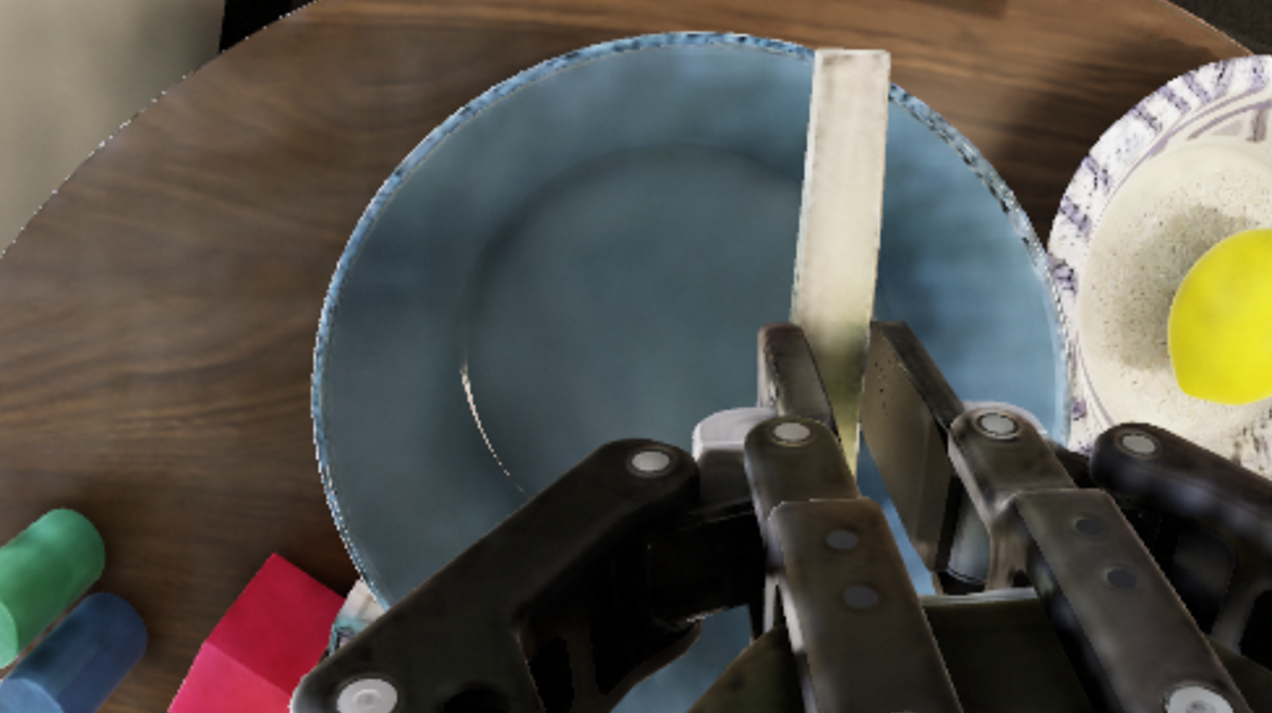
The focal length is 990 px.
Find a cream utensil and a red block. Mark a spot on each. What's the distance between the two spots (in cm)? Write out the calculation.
Cream utensil: at (852, 202), depth ~ 14.6 cm
Red block: at (254, 669), depth ~ 24.0 cm
Offset across the image ~ 16.9 cm
Depth offset = 24.0 - 14.6 = 9.4 cm
Distance = sqrt(offset across the image**2 + depth offset**2) = sqrt(16.9**2 + 9.4**2) = 19.3 cm
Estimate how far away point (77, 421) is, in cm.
27.4
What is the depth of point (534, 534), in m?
0.105
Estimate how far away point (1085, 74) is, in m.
0.259
